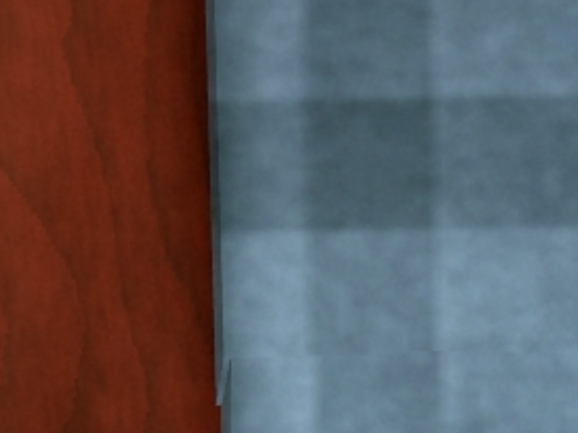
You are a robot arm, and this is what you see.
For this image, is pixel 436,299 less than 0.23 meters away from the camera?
yep
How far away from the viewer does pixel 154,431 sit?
approx. 0.164 meters
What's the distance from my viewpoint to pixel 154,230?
approx. 0.160 meters
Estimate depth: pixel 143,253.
approx. 0.160 meters
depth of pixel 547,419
approx. 0.156 meters
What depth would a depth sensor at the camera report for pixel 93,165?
approx. 0.159 meters
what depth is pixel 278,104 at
approx. 0.152 meters
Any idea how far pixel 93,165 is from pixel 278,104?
approx. 0.022 meters
